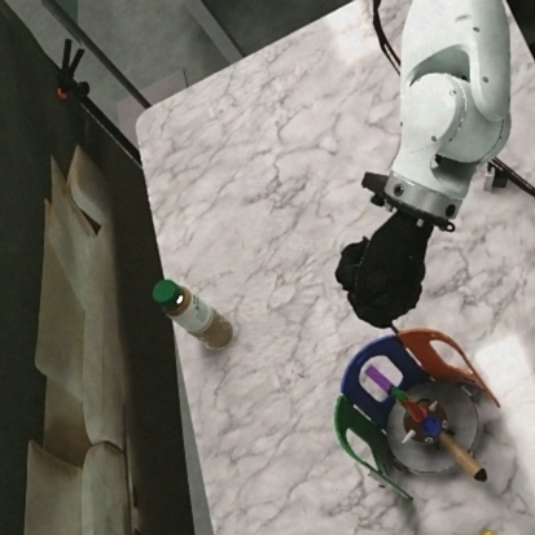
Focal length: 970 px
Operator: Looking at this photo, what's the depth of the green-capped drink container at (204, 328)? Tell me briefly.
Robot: Approximately 1.49 meters.
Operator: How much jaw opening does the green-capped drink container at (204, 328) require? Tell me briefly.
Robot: I'd put it at 0.05 meters.
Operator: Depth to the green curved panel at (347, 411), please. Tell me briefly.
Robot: About 1.24 meters.
